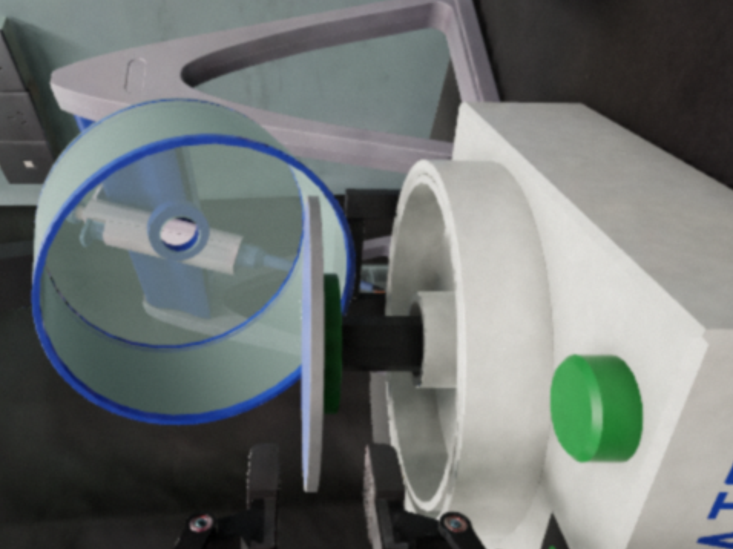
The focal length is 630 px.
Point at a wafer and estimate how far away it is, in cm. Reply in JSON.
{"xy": [313, 324], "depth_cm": 18.5}
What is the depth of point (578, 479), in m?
0.16
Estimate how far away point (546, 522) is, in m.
0.18
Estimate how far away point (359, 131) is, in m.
0.36
